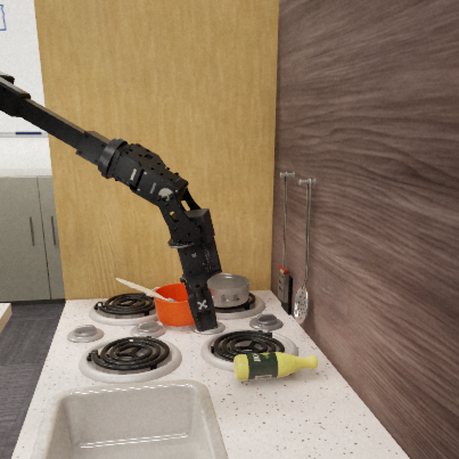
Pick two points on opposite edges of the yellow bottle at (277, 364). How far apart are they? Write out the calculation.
Real span ~ 10.9 cm
Edges: (233, 368), (317, 361)
Span in pixels = sqrt((317 - 233)**2 + (368 - 361)**2) = 84 px
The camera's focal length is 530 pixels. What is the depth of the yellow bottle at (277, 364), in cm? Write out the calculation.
Depth = focal length * real span / span in pixels = 530 * 10.9 / 84 = 68.8 cm
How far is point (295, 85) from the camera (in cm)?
81.1
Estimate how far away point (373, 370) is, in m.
0.594
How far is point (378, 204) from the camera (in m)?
0.557
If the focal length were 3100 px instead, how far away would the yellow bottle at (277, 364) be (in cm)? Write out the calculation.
Depth = focal length * real span / span in pixels = 3100 * 10.9 / 84 = 402.3 cm
